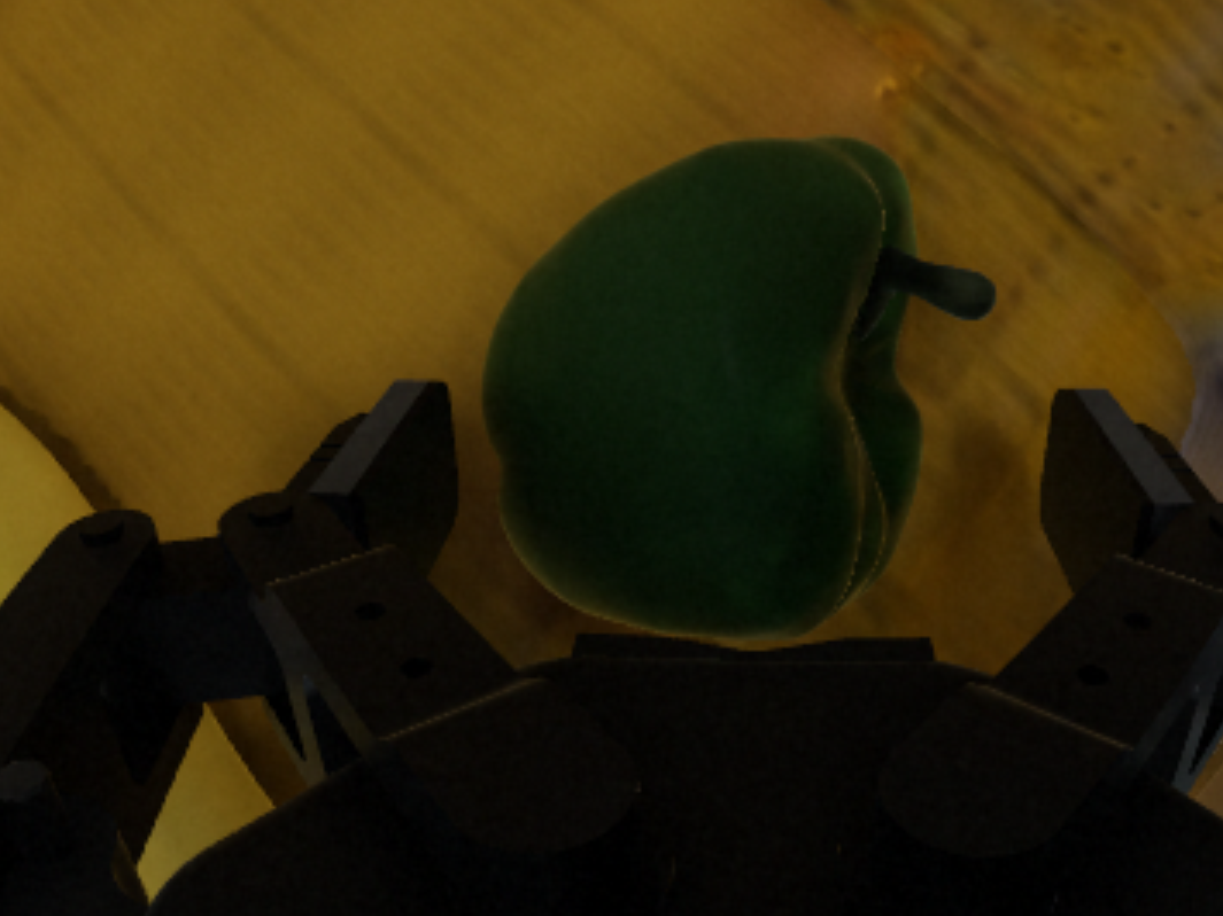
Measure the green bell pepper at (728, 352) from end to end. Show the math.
Real size ~ 6.9 cm
Edge pixels: (621, 622), (816, 134)
Size in the image = sqrt((816 - 621)**2 + (622 - 134)**2) = 526 px
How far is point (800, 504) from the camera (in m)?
0.120
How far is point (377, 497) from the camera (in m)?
0.117
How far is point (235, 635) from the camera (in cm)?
10.3
